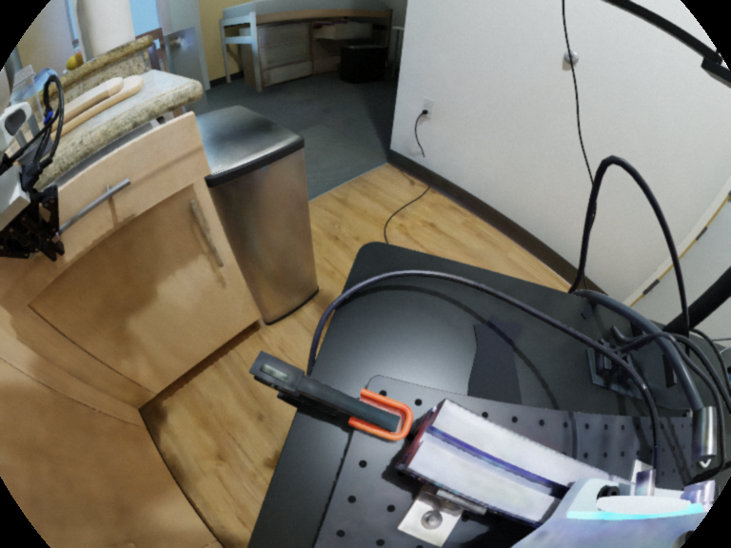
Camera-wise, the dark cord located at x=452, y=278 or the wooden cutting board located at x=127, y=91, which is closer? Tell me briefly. Should be the dark cord.
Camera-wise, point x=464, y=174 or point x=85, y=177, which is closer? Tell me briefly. Should be point x=85, y=177.
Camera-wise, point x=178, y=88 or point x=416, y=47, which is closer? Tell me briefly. Should be point x=178, y=88.
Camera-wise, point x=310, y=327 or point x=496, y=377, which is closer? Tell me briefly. Should be point x=496, y=377.
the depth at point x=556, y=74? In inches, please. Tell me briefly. Estimated at 29.5 in.
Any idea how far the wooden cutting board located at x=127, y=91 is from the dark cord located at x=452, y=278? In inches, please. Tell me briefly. Best guess: 23.9 in.
